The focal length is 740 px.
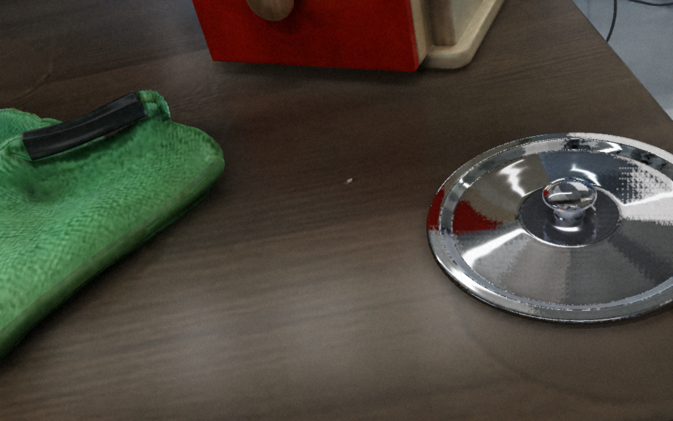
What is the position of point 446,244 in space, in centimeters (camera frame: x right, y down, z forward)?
(3.8, 1.2, 25.5)

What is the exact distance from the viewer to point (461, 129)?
0.31m

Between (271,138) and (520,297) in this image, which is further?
(271,138)

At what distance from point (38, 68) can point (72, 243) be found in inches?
8.56

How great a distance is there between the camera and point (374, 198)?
0.940 ft

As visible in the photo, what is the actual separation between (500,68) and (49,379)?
0.23 meters

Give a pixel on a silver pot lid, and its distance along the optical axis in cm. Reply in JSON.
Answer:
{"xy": [595, 207], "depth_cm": 25.4}

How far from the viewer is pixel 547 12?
37.7 cm

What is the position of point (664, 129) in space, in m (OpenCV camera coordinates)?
(0.126, -0.031, 0.285)

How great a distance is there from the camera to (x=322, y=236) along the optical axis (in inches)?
10.84

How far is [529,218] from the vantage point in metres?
0.26

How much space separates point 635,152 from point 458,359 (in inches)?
4.46

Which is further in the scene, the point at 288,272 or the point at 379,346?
the point at 288,272

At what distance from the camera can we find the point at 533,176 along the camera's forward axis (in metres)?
0.28

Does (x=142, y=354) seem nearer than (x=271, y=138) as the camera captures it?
Yes

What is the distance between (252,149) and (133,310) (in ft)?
0.32

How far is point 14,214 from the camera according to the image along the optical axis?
0.29 meters

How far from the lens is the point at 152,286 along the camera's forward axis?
272 millimetres
